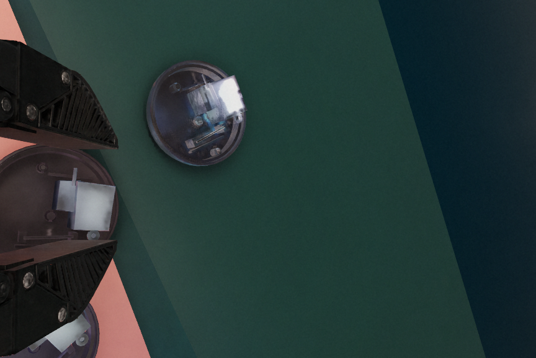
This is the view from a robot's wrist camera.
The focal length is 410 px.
1. Given the gripper's current pointing direction, how far ahead of the fingertips is the surface at (461,201)?
roughly 0.263m
2. Given the gripper's current pointing direction, how far ahead of the fingertips is the dark housing at pixel (199,114)?
roughly 0.065m
3. Given the gripper's current pointing direction, how far ahead of the fingertips is the surface at (125,308)?
roughly 0.047m
4. Given the gripper's current pointing direction, how far ahead of the fingertips is the surface at (4,21)?
roughly 0.009m
5. Is it a move to the right to line the TCP up with the dark housing at pixel (199,114)? True or false?
true
